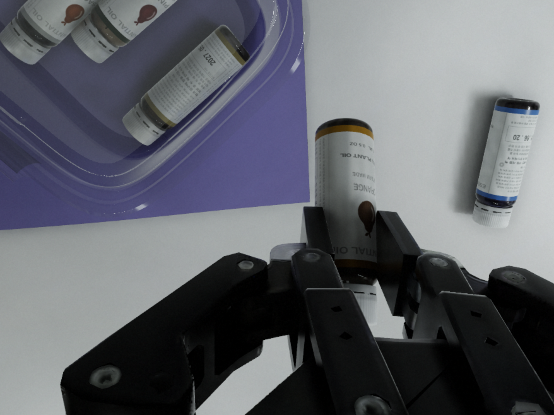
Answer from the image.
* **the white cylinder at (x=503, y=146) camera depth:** 10.5 in
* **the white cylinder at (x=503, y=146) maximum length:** 2.6 in
